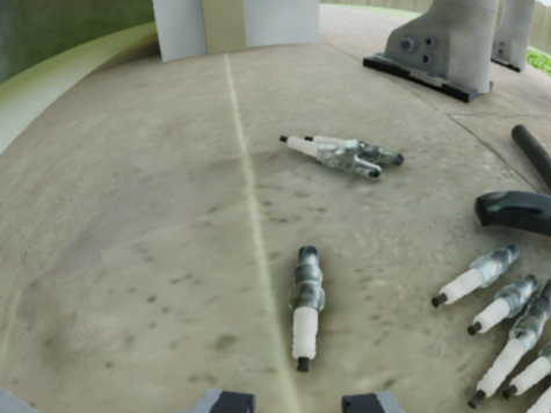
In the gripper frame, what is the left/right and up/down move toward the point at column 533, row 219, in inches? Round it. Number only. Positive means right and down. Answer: (+6, -3)
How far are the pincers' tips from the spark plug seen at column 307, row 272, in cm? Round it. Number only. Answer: 7
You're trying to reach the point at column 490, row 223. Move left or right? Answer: right
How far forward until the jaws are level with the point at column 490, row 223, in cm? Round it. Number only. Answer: 9
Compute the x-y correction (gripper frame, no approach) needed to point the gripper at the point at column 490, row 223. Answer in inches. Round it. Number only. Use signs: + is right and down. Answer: (+5, -3)
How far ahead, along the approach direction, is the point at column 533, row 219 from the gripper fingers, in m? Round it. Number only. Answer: 0.07
